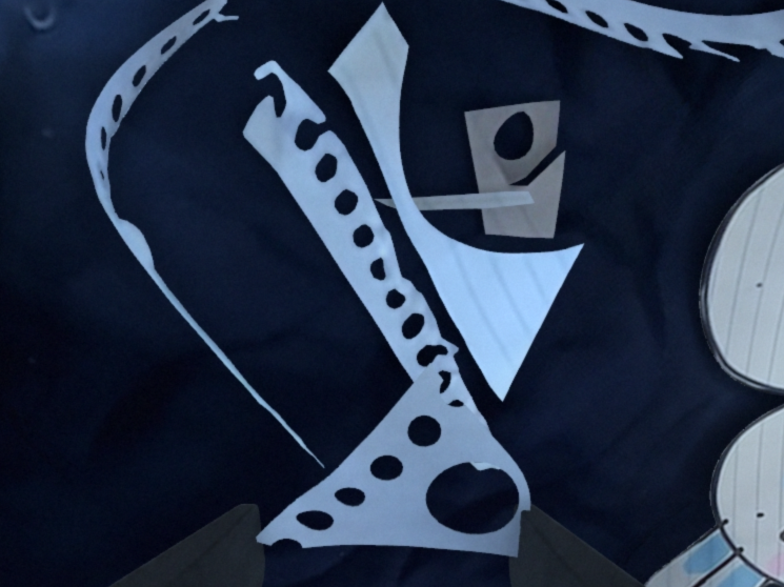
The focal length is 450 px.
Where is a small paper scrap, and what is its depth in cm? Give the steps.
Position in the image: (499, 180)
Endpoints: (511, 105), (525, 237)
Span in the image = √((525 − 511)² + (237 − 105)²) = 133 px
True span ≈ 3.2 cm
Distance from the camera = focal length × true span / span in the image = 450 × 3.2 / 133 = 10.8 cm
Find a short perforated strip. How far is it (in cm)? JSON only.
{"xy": [357, 261], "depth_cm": 11.4}
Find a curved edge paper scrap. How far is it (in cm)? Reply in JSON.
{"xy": [483, 289], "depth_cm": 12.3}
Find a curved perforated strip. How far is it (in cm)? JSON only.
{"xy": [767, 34], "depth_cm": 10.1}
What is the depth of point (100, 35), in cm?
10.1
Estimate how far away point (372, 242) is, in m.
0.113
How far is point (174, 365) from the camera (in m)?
0.123
